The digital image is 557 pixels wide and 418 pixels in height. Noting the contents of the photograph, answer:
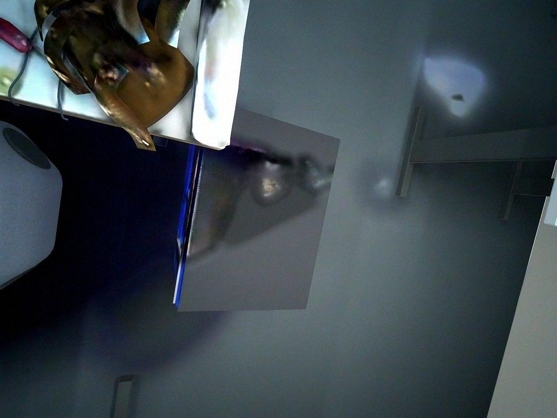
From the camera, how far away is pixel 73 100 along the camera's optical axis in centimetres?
31.2

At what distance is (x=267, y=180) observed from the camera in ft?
2.55

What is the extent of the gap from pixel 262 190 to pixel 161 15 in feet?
1.71

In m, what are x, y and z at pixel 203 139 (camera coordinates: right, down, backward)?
(-0.105, -0.098, -0.358)

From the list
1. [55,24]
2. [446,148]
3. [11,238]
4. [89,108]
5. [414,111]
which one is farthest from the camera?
[414,111]

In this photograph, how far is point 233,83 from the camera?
31.8cm

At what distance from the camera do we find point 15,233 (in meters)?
0.67

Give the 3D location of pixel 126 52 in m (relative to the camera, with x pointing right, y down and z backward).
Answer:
(-0.168, -0.174, -0.283)

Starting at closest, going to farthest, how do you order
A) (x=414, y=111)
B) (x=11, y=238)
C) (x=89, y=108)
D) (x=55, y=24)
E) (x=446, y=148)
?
(x=55, y=24), (x=89, y=108), (x=11, y=238), (x=446, y=148), (x=414, y=111)

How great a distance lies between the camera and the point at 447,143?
1.28 m

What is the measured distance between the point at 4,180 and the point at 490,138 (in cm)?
168.5

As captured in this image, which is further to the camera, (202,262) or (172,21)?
(202,262)

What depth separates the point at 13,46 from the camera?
0.28 meters

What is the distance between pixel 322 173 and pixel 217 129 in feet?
1.82

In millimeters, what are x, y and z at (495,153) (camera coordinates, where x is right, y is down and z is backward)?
(918, -235, -1081)

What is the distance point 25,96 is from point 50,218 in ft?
2.24

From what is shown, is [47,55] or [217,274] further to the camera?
[217,274]

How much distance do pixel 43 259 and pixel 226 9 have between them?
1.01 metres

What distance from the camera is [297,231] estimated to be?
844 millimetres

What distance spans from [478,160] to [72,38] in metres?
1.43

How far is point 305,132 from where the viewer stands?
802 mm

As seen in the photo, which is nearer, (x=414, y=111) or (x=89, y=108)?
(x=89, y=108)

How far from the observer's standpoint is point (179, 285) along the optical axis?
726 millimetres
